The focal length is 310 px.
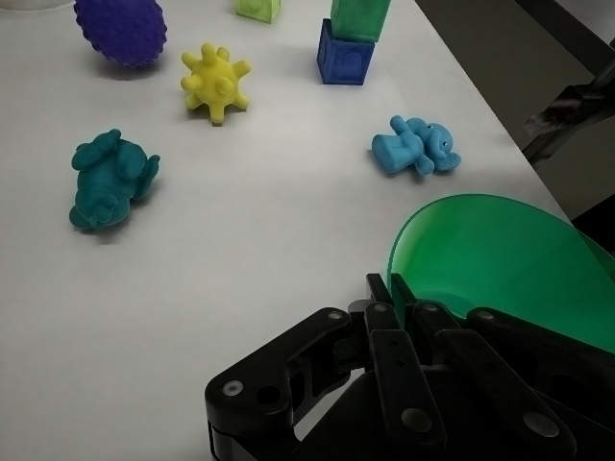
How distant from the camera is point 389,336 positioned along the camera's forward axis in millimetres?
94

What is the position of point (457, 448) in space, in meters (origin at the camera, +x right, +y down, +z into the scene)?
(0.032, 0.046, 0.065)

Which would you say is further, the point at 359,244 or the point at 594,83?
the point at 594,83

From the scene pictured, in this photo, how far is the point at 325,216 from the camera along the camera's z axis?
0.29m

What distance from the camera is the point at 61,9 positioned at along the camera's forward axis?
1.323 feet

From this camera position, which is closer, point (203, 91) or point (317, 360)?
point (317, 360)

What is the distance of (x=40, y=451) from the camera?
0.17 m

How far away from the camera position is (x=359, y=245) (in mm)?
275

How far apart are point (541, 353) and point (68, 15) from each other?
58.2cm

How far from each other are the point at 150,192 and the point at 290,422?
254 mm

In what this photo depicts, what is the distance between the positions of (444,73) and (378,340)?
1.557 feet

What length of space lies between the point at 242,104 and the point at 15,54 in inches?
10.46

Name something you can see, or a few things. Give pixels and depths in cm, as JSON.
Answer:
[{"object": "light blue toy", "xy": [438, 141], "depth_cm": 31.4}, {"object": "blue block", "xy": [348, 55], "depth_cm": 36.3}, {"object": "yellow spiky toy", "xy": [215, 84], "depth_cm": 29.9}]

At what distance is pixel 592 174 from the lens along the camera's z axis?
1544 mm

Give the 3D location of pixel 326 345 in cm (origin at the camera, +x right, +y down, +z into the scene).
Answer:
(0.7, 4.2, 11.3)

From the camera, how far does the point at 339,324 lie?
4.33 inches

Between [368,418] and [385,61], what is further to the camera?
[385,61]

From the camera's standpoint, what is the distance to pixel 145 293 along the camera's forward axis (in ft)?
0.75
